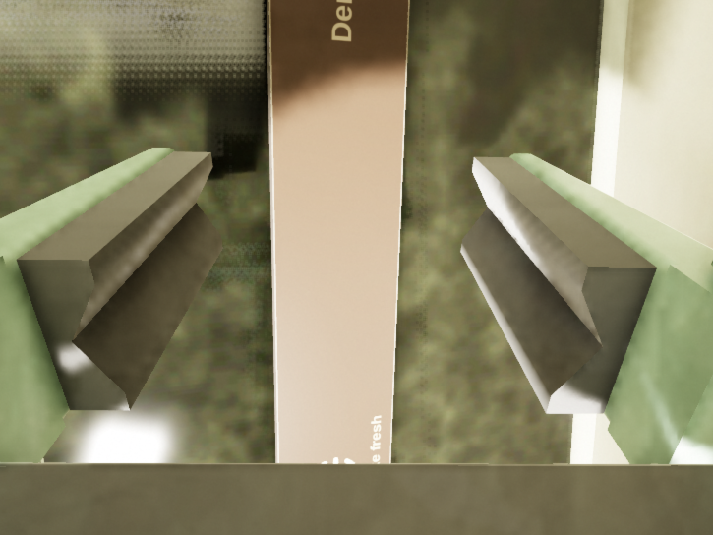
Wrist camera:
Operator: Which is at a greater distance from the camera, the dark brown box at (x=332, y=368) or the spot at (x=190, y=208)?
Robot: the dark brown box at (x=332, y=368)
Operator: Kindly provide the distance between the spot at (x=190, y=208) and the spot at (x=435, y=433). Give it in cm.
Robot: ~10.8cm
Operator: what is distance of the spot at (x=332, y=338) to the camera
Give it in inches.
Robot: ~4.5in
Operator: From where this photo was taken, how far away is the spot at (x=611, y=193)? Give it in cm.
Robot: ~14.2cm
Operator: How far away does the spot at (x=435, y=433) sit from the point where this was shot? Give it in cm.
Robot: ~15.2cm
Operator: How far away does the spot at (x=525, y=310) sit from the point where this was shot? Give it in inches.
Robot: ~2.8in
